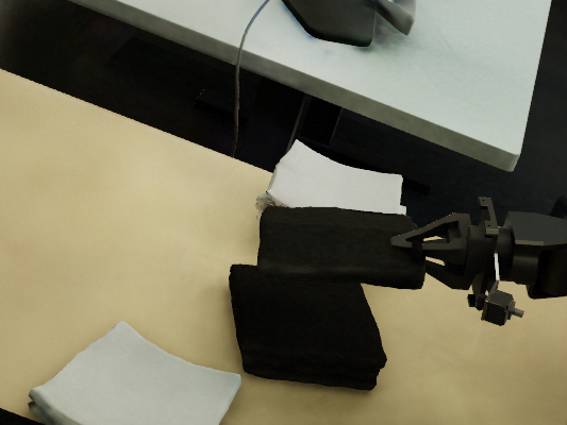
depth from camera for the spot at 65,107
Roughly is fine. Tell me briefly.
Roughly 1.8 meters.

What's the depth of the folded black towel at 320,256 in this frame? Roughly is fine. Tell me briefly.
Roughly 1.4 meters.

Distance from camera: which is greater, the spot at 255,36 or the spot at 500,322? Answer in a sentence.
The spot at 255,36 lies farther out.

Of the spot at 64,218 and the spot at 421,284, which sits deeper in the scene? Answer in a sentence.
The farther one is the spot at 64,218.

Check which of the spot at 443,116 and the spot at 420,335 is farther from the camera. Answer in a sentence.
It's the spot at 443,116.

Can you estimate how far the spot at 500,322 is from the spot at 255,36? Roughly is fine. Tell me briefly.
Somewhere around 0.8 meters.

